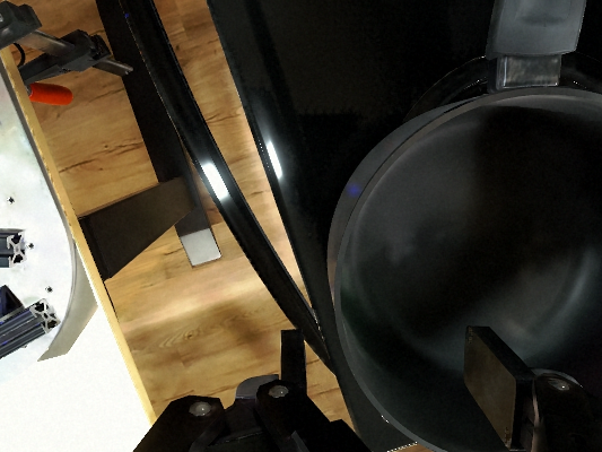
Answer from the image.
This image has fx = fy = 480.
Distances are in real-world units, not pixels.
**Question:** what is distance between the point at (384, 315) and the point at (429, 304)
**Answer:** 30 millimetres

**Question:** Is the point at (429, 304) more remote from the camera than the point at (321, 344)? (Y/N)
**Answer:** N

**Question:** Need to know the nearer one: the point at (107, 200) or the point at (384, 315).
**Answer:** The nearer one is the point at (384, 315).

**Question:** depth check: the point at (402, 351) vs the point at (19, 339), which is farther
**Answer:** The point at (19, 339) is deeper.

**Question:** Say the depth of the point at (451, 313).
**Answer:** It's about 313 millimetres away.

